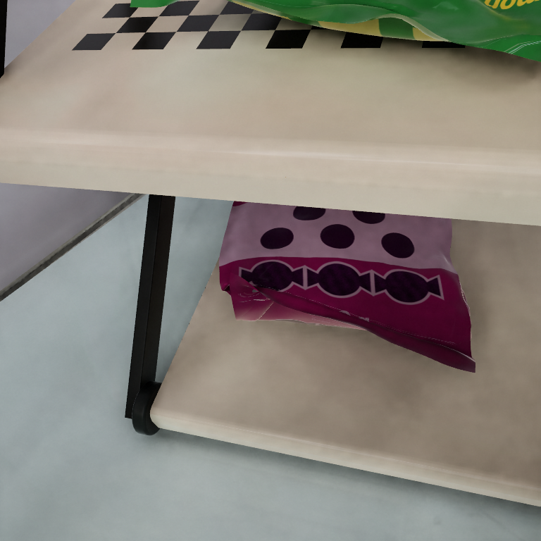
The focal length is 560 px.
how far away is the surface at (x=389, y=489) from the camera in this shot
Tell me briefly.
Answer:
Somewhere near 31.0 cm.
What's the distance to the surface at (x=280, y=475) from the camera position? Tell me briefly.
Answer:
Around 32.4 cm.
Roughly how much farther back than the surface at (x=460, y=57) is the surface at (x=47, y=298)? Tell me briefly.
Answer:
The surface at (x=47, y=298) is farther by 29.1 cm.
